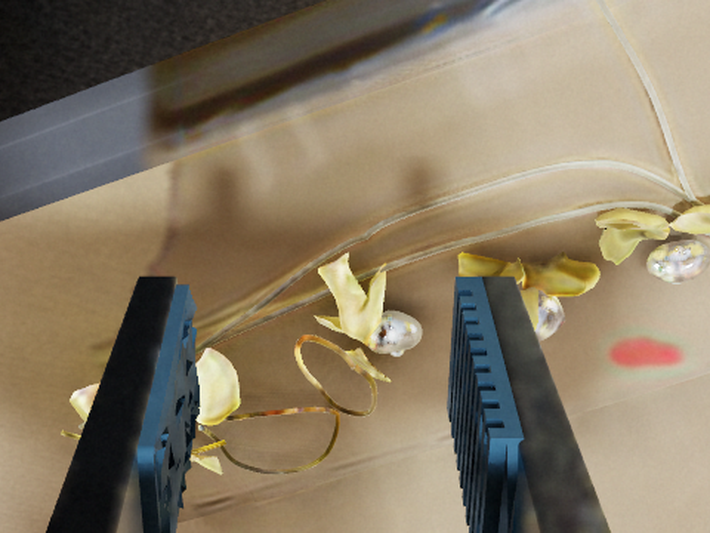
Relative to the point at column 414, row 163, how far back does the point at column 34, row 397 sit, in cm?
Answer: 6.8
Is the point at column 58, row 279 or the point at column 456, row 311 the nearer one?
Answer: point at column 456, row 311
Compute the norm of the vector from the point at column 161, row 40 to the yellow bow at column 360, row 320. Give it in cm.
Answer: 10.7
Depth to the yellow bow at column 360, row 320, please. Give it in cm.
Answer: 34.1
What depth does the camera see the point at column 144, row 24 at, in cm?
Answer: 27.6
